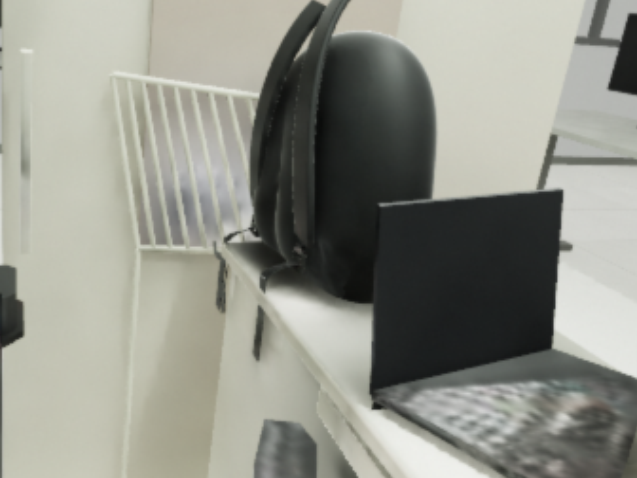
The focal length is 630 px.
* **the spot at pixel (268, 264)-the spot at pixel (507, 224) closer to camera:** The spot at pixel (507, 224)
* **the spot at pixel (400, 137) / the rucksack at (366, 95) distance:** 2.9 inches
* **estimated depth of the rucksack at (366, 95):** 35.4 inches
* **Euclidean the laptop at (471, 332)–the spot at pixel (319, 147):** 12.7 inches
* **the laptop at (471, 332) depth value:** 32.6 inches
* **point-to-point distance the spot at pixel (603, 418)–the spot at pixel (501, 332):** 5.2 inches
